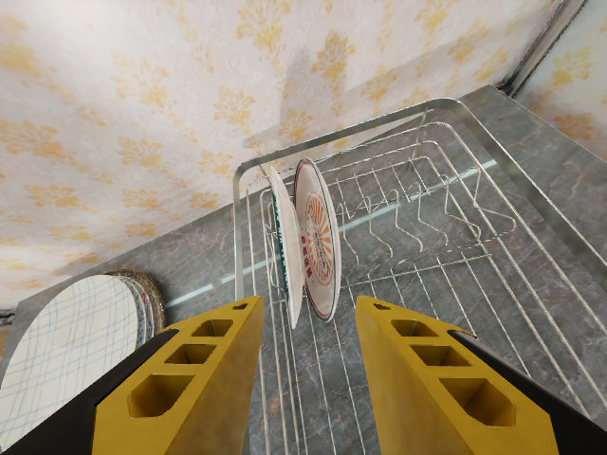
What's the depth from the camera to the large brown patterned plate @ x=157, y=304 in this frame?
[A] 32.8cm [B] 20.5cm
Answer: A
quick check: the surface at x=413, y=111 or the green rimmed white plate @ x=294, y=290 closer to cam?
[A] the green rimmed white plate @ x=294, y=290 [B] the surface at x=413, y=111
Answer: A
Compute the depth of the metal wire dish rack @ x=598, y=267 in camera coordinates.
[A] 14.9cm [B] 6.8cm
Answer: A
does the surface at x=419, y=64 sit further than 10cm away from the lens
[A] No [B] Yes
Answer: B
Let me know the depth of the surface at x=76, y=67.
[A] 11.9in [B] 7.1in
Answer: B
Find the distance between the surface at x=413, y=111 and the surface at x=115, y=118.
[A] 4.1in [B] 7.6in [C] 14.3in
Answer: C
